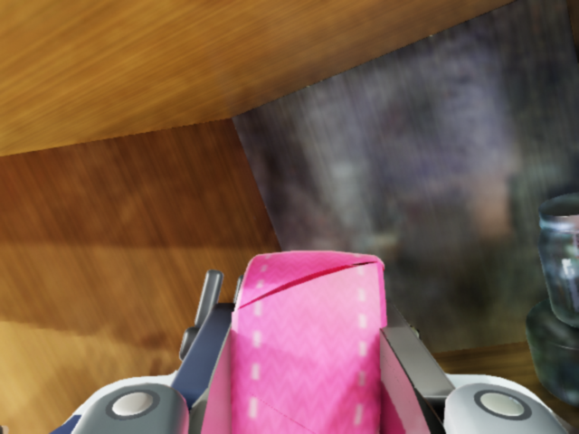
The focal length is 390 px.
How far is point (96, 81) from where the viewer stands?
13.3 cm

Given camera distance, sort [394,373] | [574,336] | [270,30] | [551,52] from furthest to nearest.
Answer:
[551,52]
[574,336]
[270,30]
[394,373]

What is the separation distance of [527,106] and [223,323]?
0.396m

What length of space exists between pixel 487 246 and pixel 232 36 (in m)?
0.373

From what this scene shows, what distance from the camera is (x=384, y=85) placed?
39.4 cm

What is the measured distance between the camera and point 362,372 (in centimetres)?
7.1

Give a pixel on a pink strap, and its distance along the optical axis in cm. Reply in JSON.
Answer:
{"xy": [289, 387], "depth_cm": 7.0}

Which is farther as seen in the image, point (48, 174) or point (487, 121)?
point (487, 121)

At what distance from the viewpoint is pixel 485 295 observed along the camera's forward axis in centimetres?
43.1

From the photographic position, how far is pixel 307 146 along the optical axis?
1.430ft

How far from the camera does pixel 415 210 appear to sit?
0.424 meters

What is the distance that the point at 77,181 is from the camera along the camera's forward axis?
0.762ft

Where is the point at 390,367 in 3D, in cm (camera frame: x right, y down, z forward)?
(1.7, 2.5, 6.5)

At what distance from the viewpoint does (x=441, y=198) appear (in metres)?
0.413

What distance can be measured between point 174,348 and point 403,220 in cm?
27.7

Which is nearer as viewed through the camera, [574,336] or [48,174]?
[48,174]

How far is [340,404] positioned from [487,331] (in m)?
0.442

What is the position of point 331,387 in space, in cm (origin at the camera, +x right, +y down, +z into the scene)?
(0.8, 3.1, 7.0)
